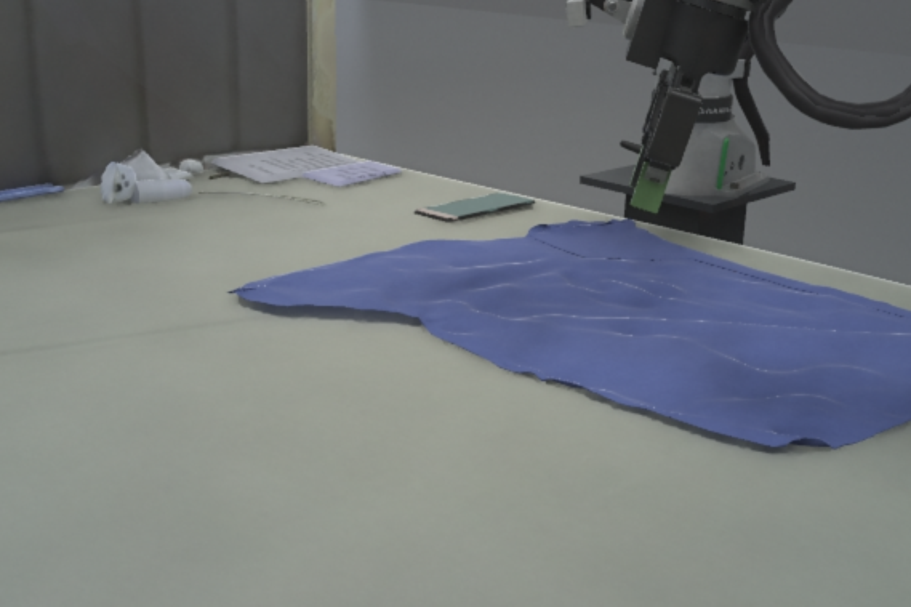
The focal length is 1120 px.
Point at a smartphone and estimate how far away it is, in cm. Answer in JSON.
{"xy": [460, 213], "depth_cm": 152.3}
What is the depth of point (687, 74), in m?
0.895
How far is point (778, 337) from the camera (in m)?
1.081
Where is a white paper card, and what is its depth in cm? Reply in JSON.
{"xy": [260, 168], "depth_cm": 173.1}
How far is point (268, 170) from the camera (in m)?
1.726
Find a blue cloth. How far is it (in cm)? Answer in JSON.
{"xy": [774, 383], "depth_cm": 98.3}
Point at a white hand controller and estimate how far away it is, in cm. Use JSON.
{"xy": [119, 191], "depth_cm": 152.5}
